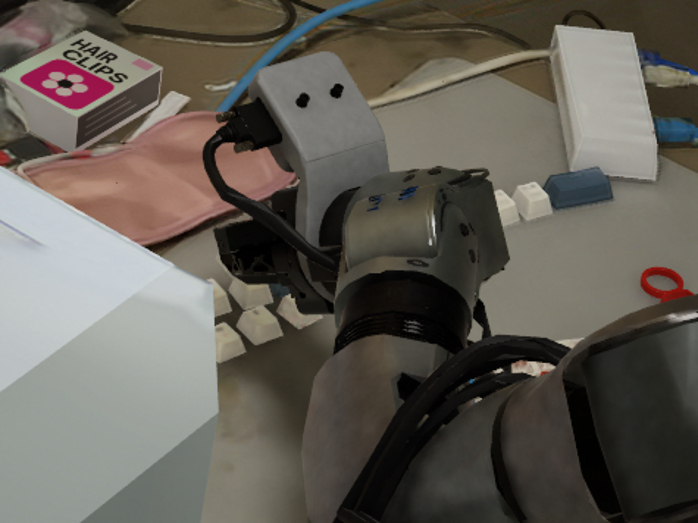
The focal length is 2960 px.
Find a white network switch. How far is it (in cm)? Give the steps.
Position in the image: (614, 96)
Endpoints: (560, 110), (646, 95)
Size in the image = √((646 - 560)² + (110 - 95)²) = 87 px
Physical size ≈ 5.0 cm
Depth = focal length · physical size / size in the image = 2960 · 5.0 / 87 = 170.1 cm
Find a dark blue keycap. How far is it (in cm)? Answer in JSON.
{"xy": [557, 193], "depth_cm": 163.4}
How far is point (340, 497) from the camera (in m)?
1.17
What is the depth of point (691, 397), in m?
1.01
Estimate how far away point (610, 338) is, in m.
1.02
